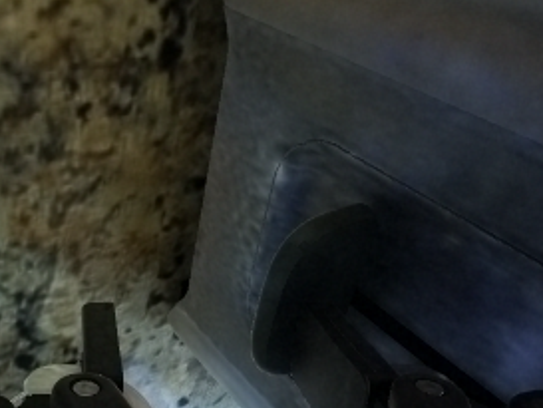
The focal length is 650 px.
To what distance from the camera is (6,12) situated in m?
0.167

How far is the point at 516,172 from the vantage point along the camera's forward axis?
138 millimetres

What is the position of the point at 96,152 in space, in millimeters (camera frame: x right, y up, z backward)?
(-56, 17, -207)

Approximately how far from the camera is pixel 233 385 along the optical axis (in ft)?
0.734

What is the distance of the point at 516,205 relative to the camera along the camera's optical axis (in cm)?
13.9

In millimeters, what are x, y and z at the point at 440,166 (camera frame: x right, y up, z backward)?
(32, 7, -149)

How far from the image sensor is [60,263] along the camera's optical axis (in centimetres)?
21.9

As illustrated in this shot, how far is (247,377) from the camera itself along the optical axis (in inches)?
8.46

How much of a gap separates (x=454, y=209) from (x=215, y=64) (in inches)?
4.04

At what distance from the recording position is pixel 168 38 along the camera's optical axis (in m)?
0.205

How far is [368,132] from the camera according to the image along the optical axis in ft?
0.530

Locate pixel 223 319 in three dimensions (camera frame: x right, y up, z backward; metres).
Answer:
(-0.016, -0.038, -0.219)

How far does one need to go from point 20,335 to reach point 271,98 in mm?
122

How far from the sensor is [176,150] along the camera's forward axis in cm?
22.9

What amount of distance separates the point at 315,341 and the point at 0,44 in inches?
4.38
